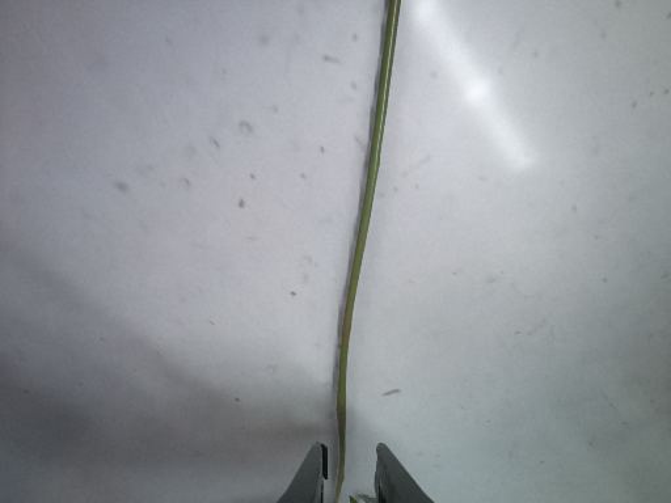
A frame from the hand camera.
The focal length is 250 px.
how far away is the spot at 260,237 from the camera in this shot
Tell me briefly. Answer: The depth at the spot at 260,237 is 92 mm.
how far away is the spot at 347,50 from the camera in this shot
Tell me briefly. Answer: The depth at the spot at 347,50 is 74 mm.
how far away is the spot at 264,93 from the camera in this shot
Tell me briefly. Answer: The depth at the spot at 264,93 is 77 mm.
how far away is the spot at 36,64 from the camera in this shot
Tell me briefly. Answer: The depth at the spot at 36,64 is 75 mm.
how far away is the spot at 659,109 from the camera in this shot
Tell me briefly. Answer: The depth at the spot at 659,109 is 79 mm.
